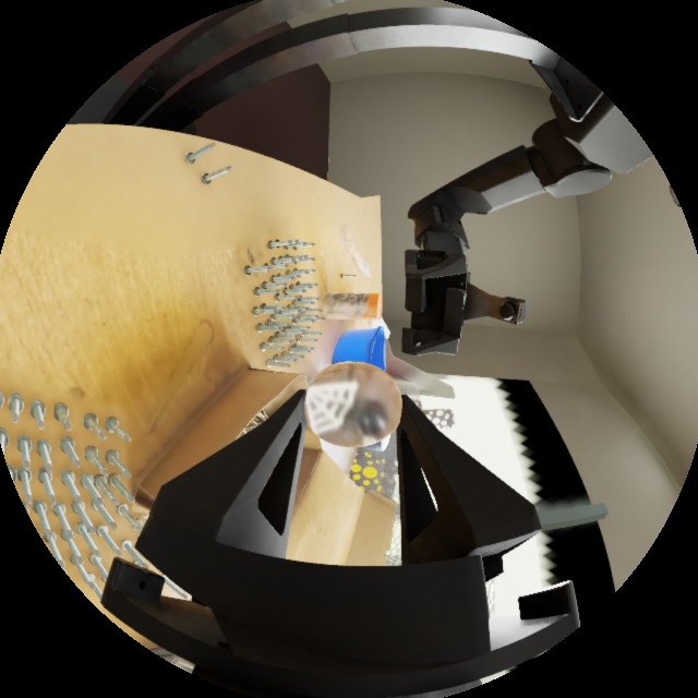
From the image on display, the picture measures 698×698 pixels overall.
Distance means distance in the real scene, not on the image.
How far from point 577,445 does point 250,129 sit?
259.9 cm

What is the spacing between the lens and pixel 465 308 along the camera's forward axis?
0.27 meters

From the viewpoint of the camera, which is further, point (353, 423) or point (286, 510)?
point (353, 423)

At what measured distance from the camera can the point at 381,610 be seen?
0.97 inches

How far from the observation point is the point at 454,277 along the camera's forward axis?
0.26 metres

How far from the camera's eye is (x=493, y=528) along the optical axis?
34 mm

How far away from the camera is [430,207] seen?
18.31 inches

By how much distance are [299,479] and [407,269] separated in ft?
0.97

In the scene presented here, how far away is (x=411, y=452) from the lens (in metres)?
0.10

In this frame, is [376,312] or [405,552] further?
[376,312]

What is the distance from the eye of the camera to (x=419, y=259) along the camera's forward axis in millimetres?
240

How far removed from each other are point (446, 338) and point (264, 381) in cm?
20.9

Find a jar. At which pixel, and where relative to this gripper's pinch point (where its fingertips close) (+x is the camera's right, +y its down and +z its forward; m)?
[343, 307], offset (-0.014, -0.113, 0.410)

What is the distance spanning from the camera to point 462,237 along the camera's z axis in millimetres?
450

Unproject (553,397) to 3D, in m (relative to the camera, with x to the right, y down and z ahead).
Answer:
(1.415, 0.336, 1.294)

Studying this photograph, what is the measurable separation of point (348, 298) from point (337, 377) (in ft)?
1.44

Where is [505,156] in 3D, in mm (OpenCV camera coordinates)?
(286, -352, 294)

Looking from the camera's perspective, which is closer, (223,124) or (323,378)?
(323,378)
